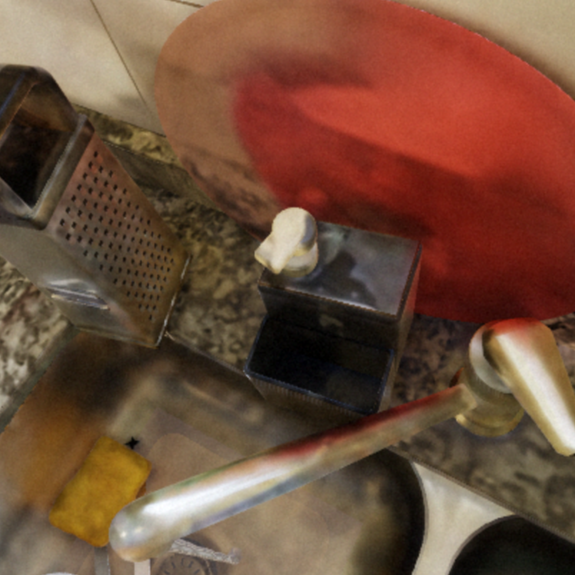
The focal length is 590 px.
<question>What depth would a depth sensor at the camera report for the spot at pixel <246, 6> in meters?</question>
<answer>0.294 meters</answer>
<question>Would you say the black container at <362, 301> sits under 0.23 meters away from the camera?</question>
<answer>no</answer>
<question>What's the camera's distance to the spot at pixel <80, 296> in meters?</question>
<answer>0.403 meters</answer>
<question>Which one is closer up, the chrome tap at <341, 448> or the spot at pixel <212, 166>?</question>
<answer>the chrome tap at <341, 448></answer>
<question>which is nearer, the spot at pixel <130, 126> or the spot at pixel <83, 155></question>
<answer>the spot at pixel <83, 155></answer>
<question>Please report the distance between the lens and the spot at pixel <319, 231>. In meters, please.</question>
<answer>0.354 meters</answer>
